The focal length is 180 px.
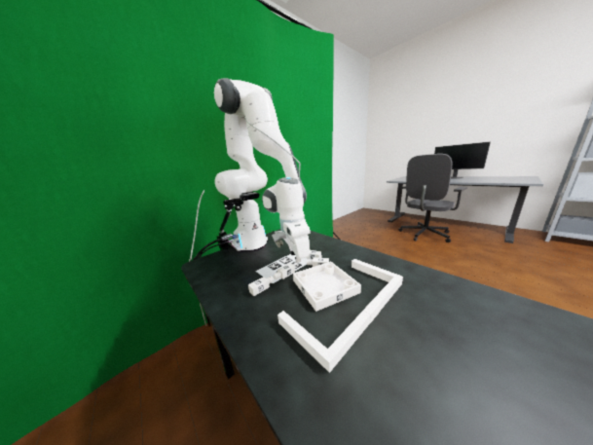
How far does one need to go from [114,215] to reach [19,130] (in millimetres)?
432

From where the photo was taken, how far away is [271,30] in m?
1.324

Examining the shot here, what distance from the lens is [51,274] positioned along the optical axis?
0.819m

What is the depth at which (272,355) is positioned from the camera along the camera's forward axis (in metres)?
0.402

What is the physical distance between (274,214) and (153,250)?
2.985 feet

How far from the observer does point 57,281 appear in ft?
2.746

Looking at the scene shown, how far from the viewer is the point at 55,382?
867mm

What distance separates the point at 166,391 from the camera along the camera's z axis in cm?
97.2

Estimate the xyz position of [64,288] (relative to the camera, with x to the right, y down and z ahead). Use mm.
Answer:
(-1143, 326, 856)

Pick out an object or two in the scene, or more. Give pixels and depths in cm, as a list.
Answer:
- white square tabletop (330, 290): 58.5 cm

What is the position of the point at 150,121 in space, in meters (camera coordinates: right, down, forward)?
(-0.789, -0.545, 0.956)

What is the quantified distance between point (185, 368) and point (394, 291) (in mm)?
1309

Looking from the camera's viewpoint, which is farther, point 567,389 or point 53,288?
point 53,288

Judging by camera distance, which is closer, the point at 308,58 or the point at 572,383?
the point at 572,383

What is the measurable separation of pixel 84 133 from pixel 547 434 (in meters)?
1.630

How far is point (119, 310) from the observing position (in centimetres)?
102.3

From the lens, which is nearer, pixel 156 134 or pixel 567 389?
pixel 567 389

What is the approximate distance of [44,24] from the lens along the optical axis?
0.697 metres
